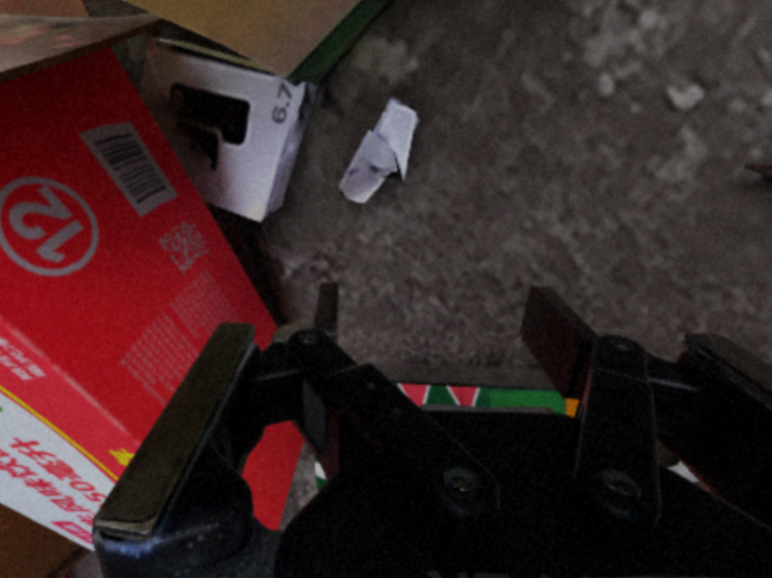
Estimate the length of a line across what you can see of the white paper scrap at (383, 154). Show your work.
True span ≈ 3.7 cm
Edges: (361, 142), (407, 167)
Span in pixels = √((407 - 361)² + (167 - 142)²) = 52 px
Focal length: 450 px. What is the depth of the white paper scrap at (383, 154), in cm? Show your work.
Distance from the camera = focal length × true span / span in pixels = 450 × 3.7 / 52 = 32.0 cm
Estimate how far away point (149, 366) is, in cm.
24.7
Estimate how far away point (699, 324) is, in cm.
30.8
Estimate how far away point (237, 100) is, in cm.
32.5
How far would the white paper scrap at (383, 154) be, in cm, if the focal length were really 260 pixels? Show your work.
Distance from the camera = focal length × true span / span in pixels = 260 × 3.7 / 52 = 18.5 cm
